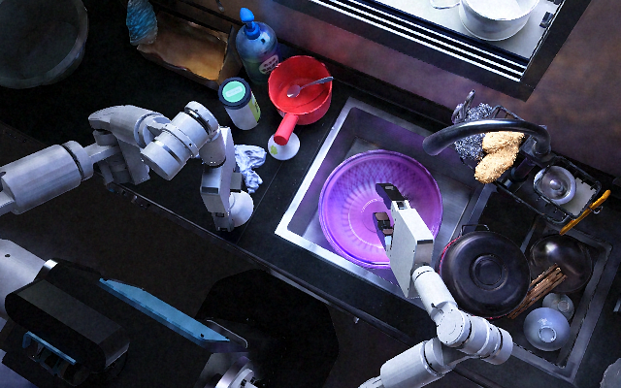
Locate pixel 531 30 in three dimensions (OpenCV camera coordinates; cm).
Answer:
(50.9, -37.7, 121.3)

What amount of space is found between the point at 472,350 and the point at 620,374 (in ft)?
1.275

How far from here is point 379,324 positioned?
132.9 centimetres

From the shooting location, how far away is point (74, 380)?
0.645 meters

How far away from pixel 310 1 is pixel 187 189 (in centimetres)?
61.3

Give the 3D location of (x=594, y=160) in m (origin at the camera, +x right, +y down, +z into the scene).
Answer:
(0.681, -0.080, 1.263)

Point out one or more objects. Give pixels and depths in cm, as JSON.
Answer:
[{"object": "dark bowl", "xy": [577, 253], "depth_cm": 130.6}, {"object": "chopsticks", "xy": [549, 278], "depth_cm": 129.7}, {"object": "yellow sponge", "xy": [494, 144], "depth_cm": 112.3}, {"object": "red plastic scoop", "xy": [320, 94], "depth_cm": 152.2}, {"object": "black pot", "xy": [477, 271], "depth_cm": 125.1}, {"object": "pale blue dish", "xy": [549, 321], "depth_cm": 128.2}]

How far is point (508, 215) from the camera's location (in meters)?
1.487

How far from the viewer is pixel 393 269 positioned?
46.51 inches

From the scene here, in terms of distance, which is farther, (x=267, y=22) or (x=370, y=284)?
(x=267, y=22)

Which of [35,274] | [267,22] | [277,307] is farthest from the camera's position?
[277,307]

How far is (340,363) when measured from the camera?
6.741 feet

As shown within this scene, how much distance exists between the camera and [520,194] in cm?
138.3

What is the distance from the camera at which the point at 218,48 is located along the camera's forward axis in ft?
4.932

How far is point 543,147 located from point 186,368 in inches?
32.26

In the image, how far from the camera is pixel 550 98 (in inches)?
44.27

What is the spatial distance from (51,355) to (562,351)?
1171 millimetres

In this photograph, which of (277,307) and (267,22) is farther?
(277,307)
